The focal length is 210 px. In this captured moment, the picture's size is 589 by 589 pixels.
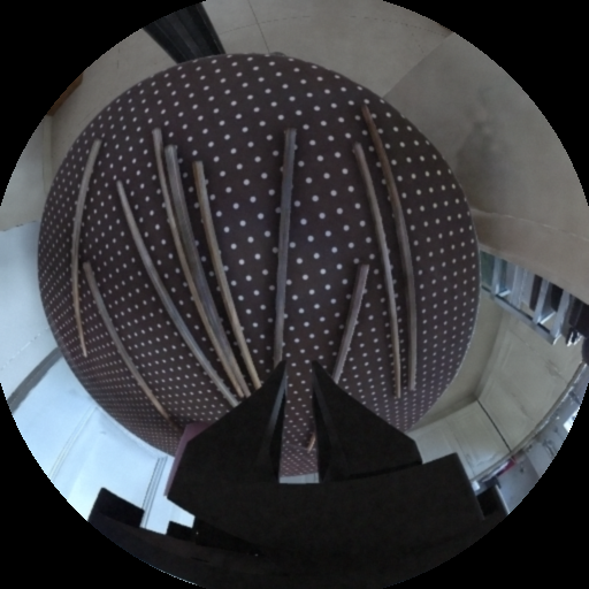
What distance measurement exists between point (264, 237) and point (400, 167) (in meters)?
0.10

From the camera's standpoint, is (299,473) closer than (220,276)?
No

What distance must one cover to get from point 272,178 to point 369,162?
6.4cm

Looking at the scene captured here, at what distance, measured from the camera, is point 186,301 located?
0.490ft

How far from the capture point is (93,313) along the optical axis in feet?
0.50

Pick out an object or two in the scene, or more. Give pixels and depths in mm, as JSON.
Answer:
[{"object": "brown wooden chopstick", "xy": [227, 296], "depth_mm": 142}]

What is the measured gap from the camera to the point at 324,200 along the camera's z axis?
0.12m

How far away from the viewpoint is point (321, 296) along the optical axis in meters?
0.15

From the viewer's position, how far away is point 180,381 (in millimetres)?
185

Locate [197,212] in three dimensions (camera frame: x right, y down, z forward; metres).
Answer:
(-0.065, -0.055, 0.123)

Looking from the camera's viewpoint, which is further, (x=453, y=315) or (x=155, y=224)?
(x=453, y=315)

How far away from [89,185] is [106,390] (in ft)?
0.91

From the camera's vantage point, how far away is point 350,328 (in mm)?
153

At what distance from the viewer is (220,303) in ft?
0.49

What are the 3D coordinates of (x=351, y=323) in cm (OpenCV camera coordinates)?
(4.2, 2.2, 15.2)

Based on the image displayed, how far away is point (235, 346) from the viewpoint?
166 mm

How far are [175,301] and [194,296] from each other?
2.4 centimetres

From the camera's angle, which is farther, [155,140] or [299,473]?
[299,473]
